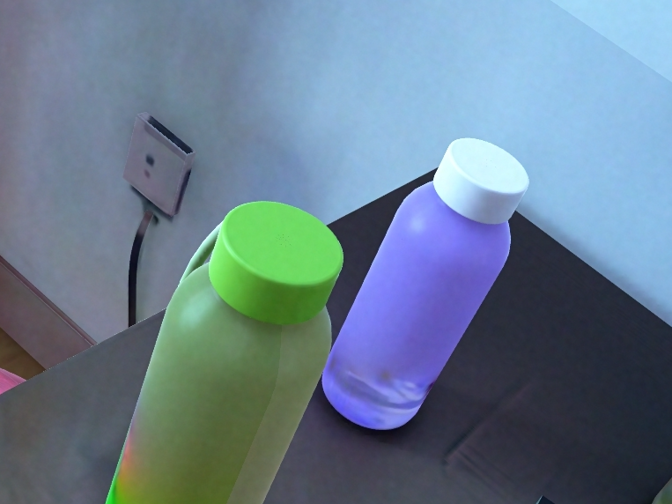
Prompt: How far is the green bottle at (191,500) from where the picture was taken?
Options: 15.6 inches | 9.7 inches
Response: 15.6 inches

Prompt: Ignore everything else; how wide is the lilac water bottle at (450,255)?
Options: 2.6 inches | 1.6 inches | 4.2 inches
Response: 2.6 inches

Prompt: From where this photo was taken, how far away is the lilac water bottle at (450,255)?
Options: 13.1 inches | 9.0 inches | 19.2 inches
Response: 19.2 inches

